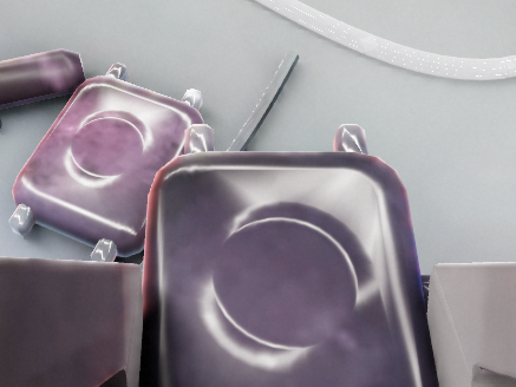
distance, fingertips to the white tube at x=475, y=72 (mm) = 118
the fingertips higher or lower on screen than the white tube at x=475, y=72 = lower
